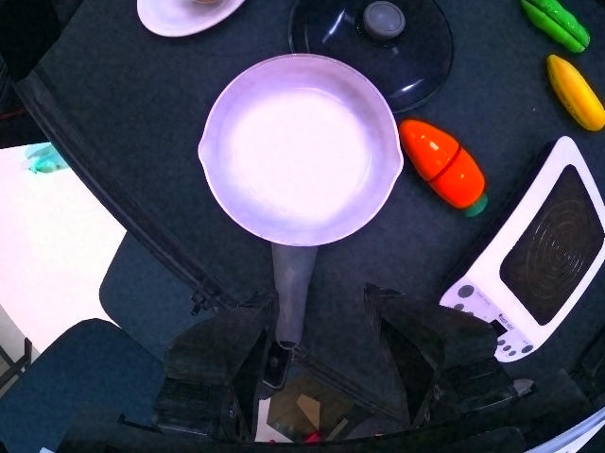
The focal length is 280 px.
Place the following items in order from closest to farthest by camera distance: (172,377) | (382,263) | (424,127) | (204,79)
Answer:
1. (172,377)
2. (424,127)
3. (204,79)
4. (382,263)

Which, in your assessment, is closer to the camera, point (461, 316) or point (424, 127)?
point (461, 316)

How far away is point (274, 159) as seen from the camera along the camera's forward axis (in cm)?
18.6

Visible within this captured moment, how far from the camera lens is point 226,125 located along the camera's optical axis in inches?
6.77

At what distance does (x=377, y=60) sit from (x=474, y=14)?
4.29 inches

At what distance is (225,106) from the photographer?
0.157m

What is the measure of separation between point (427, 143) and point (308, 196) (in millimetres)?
87

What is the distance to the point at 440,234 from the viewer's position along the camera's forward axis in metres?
0.199

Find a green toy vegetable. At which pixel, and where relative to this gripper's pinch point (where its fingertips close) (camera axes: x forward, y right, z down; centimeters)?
(542, 22), offset (-1.7, 19.2, -20.8)

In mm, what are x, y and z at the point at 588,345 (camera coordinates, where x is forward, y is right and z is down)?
(236, 435, 182)

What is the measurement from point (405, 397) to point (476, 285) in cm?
12.2

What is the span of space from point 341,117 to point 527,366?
0.363m

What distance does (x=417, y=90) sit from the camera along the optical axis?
16.2cm

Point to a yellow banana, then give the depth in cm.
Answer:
(595, 114), 13.1 cm

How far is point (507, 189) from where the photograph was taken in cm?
18.6

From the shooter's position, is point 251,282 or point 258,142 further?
point 251,282

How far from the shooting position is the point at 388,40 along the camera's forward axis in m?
0.148

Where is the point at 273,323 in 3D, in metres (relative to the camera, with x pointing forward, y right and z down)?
(0.126, -0.014, 0.045)

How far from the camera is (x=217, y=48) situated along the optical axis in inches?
6.62
